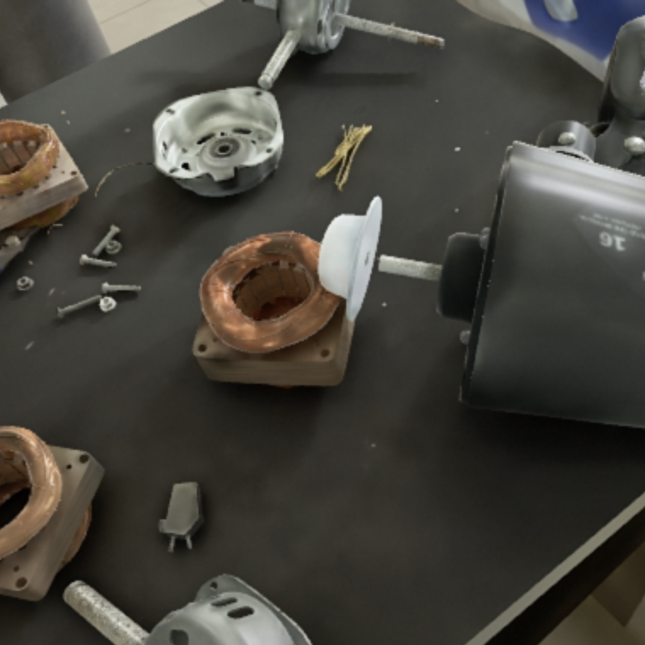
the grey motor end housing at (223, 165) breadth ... 8.4 centimeters.
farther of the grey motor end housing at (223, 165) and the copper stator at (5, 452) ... The grey motor end housing.
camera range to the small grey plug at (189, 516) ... 36.5 centimeters.
